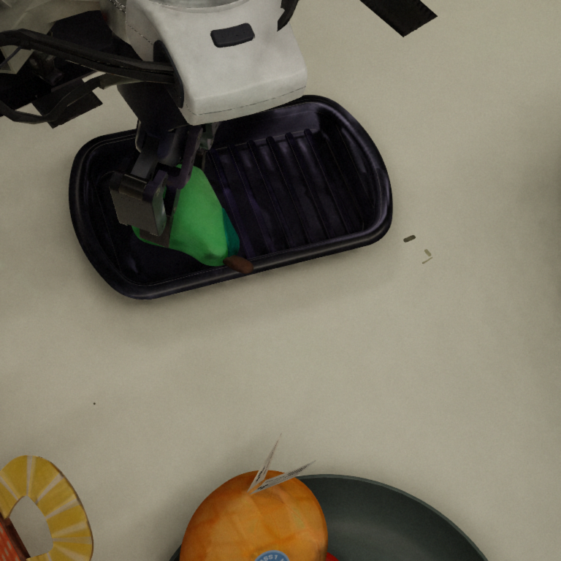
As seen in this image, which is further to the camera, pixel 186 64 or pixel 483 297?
pixel 483 297

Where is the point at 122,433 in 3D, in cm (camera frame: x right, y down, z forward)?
(-11.4, 11.0, 66.6)

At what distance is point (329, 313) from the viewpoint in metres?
0.732

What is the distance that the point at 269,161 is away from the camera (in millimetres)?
791

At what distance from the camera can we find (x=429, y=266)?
76.3 centimetres

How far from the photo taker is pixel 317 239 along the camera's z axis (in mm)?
760

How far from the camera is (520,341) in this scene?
74.0cm

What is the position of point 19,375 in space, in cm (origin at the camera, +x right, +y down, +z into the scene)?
(-19.1, 6.9, 67.8)

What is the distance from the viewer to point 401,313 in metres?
0.739

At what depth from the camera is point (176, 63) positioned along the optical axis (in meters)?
0.436

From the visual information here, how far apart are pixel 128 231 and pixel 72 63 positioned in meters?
0.187

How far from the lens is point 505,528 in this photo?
26.21 inches

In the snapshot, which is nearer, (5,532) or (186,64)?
(186,64)

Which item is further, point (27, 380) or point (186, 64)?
point (27, 380)

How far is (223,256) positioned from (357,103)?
0.922ft

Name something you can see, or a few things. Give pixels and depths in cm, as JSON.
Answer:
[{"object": "green toy produce", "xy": [208, 220], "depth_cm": 61.3}]

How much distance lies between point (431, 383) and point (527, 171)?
23.1 cm

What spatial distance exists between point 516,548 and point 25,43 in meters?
0.476
